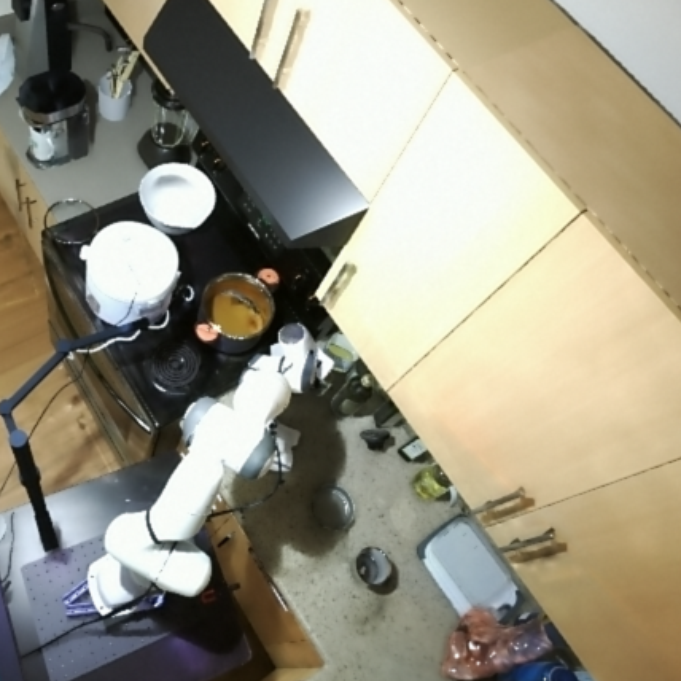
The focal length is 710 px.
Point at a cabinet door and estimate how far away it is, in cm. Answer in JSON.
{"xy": [396, 293], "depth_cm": 148.7}
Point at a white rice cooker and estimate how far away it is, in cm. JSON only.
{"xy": [153, 271], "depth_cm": 202.8}
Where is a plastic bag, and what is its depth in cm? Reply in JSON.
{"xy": [513, 646], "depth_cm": 190.7}
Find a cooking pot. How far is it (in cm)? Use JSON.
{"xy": [199, 330], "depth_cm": 208.7}
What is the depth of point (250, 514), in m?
2.064
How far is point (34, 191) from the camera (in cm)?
266.5
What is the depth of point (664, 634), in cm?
124.2
